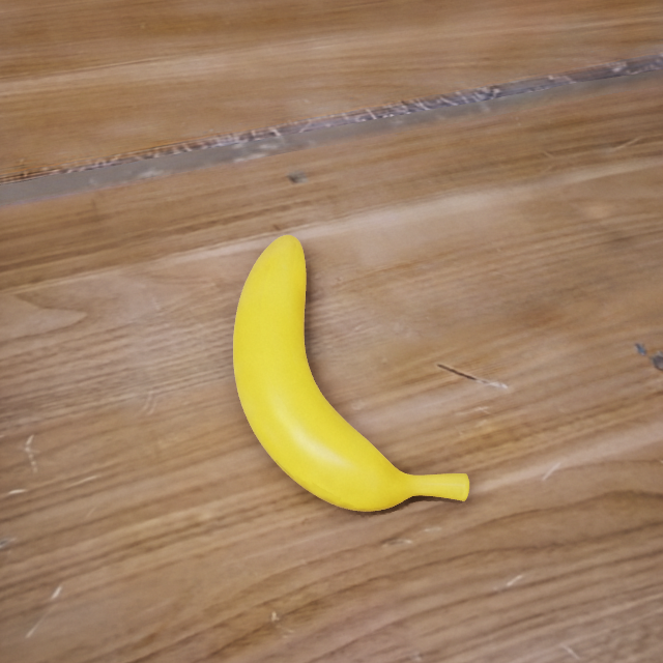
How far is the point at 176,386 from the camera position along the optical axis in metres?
0.40

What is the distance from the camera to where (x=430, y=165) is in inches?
19.91

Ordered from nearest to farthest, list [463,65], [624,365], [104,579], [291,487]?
[104,579], [291,487], [624,365], [463,65]

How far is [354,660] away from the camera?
1.098ft

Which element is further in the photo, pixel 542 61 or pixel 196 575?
pixel 542 61

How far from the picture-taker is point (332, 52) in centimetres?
56.2

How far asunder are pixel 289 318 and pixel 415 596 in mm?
143

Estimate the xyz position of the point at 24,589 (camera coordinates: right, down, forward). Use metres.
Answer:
(-0.132, 0.111, 0.340)

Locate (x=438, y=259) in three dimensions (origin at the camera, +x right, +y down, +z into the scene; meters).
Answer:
(0.062, -0.042, 0.462)

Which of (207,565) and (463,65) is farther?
(463,65)

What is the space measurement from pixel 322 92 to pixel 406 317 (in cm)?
19.0

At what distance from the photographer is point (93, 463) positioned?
0.38 meters

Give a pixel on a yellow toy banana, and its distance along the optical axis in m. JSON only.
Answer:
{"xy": [284, 367], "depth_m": 0.372}

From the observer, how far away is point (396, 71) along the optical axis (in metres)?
0.56

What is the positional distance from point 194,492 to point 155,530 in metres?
0.02

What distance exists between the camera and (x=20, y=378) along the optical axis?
39.8cm

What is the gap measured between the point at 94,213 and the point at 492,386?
247 millimetres

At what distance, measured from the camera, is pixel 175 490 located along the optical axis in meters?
0.37
